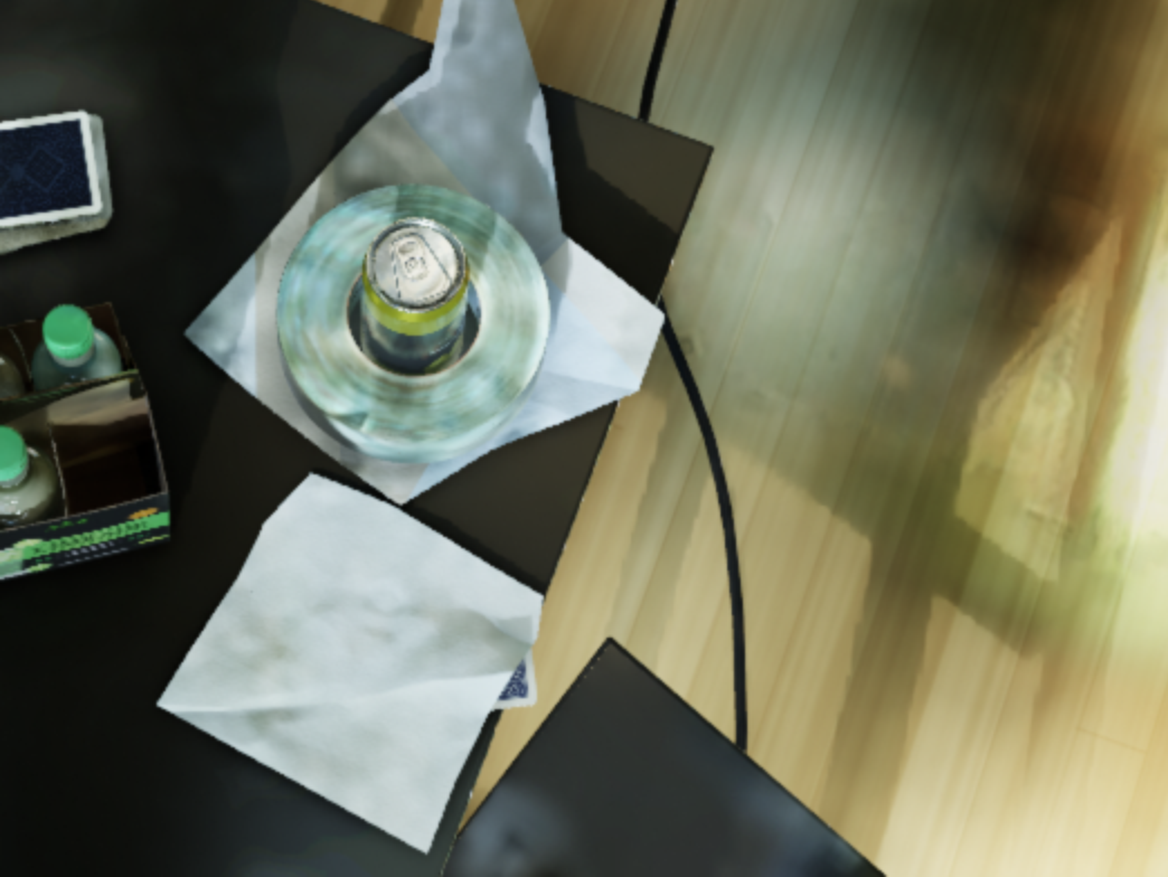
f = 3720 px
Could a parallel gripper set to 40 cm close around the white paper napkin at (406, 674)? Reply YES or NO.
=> YES
